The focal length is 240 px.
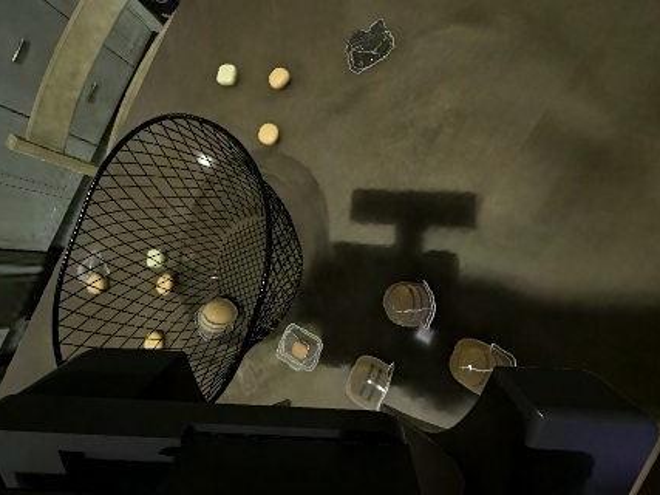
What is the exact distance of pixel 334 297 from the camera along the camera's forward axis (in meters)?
0.221

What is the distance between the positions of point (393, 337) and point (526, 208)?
148 mm

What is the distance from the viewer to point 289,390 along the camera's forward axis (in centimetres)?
22.6

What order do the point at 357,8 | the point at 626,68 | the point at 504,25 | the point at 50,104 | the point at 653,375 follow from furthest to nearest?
the point at 50,104 > the point at 357,8 > the point at 504,25 > the point at 626,68 > the point at 653,375

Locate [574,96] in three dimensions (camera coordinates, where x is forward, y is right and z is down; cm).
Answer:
(17.3, 19.1, -11.7)

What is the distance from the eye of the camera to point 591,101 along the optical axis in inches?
6.65

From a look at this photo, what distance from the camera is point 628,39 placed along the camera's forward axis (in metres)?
0.165

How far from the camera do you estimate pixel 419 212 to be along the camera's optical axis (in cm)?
20.4

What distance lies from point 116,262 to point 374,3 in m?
0.440

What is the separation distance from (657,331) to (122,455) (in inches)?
10.50

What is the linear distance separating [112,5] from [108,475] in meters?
0.724

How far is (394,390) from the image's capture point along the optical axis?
0.193 metres

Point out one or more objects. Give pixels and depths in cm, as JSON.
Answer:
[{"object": "plastic wrapper", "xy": [365, 51], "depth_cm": 22.5}, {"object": "wrapped food", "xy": [209, 322], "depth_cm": 22.5}, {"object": "wooden chair", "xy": [45, 136], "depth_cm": 44.5}, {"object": "black wire basket", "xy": [265, 194], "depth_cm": 13.0}]

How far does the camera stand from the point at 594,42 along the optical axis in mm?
173

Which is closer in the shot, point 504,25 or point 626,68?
point 626,68

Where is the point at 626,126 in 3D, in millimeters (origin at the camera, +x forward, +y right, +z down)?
(160, 217, -88)

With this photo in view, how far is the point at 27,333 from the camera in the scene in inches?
15.15

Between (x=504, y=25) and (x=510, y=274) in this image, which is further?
(x=504, y=25)
